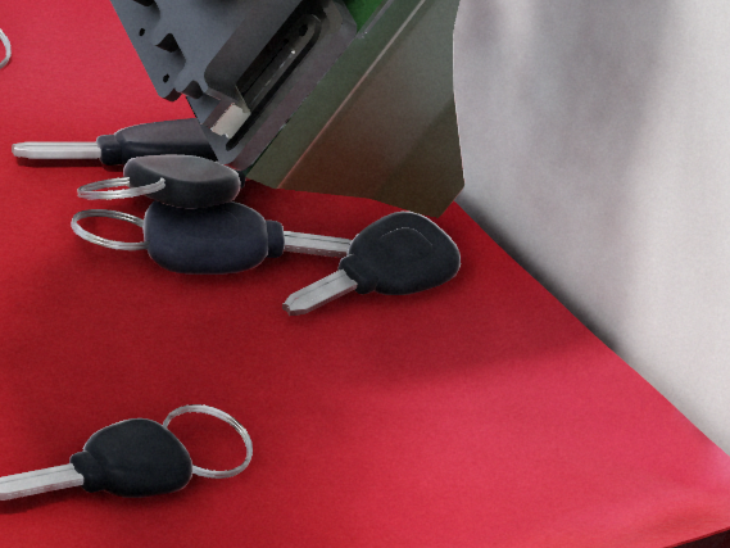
How far does the small black key located at (x=123, y=451) sit from the dark blue car key located at (x=221, y=243) in centimetres? Digits only.
=> 10.1
distance from camera to the round black key located at (x=411, y=267) in centimetres? Digits only.
=> 103.6
How far is the round black key located at (x=411, y=267) to pixel (x=36, y=280) in centimetres? Digits only.
=> 10.3
Guess how far the small black key located at (x=123, y=451) is from the lens. [centimetres] Digits only.
=> 94.9
How much is the distance from pixel (x=425, y=324) to pixel (x=606, y=53) in centimetres? Digits only.
=> 9.0
If I'm looking through this camera, how far away is the dark blue car key located at (x=221, y=243) in centimetres? Digits only.
=> 103.2
please estimate depth for pixel (x=526, y=316)
[centimetres] Digits only.
=> 103.2
Can you tell how far pixel (x=425, y=324) is from the camera in centimetres? Digits only.
=> 102.6
